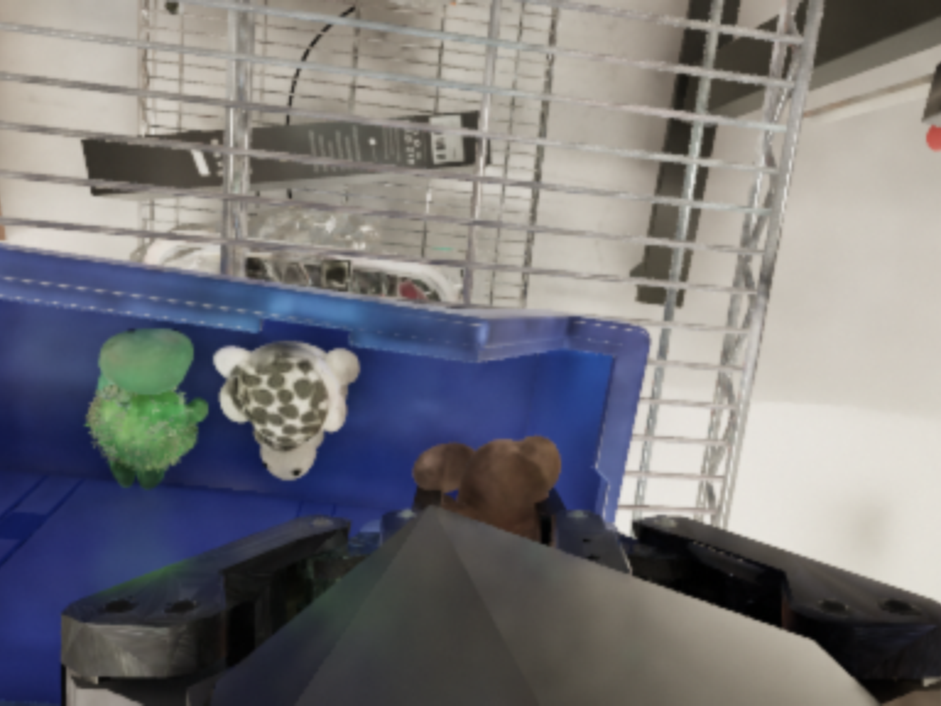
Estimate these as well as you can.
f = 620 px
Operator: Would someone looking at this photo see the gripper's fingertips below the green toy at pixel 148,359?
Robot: yes
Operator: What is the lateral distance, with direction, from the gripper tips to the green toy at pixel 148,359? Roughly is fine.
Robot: 14 centimeters left
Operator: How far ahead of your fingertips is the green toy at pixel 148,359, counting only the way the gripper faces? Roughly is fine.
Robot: around 7 centimeters
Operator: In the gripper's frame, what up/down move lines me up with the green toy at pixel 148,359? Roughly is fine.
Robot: 5 centimeters up
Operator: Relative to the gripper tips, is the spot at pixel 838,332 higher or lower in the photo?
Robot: higher
